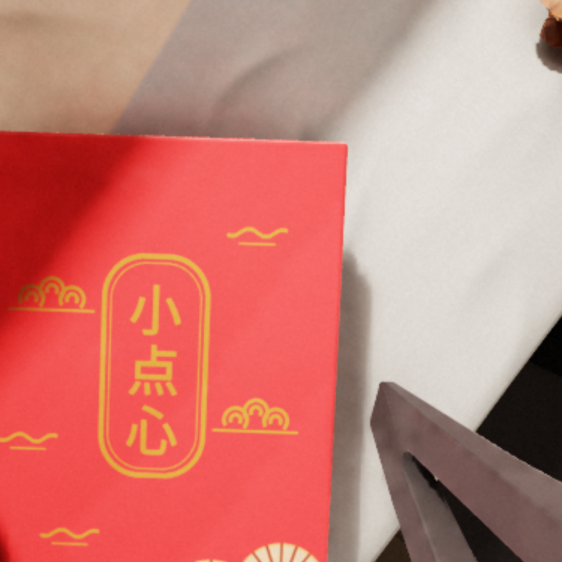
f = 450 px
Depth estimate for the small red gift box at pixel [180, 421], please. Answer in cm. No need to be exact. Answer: Roughly 10 centimetres.
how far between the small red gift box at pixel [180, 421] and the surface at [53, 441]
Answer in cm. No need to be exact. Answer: Roughly 3 centimetres.
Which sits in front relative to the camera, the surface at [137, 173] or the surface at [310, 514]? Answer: The surface at [137, 173].
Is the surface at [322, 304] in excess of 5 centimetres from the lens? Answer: Yes.
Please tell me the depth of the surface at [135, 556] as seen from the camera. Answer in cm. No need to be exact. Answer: Roughly 10 centimetres.
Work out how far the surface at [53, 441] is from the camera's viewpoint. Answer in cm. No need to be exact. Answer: Roughly 9 centimetres.
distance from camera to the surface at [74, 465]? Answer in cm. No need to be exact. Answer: Roughly 9 centimetres.
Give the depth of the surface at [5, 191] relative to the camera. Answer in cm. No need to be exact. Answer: Roughly 8 centimetres.
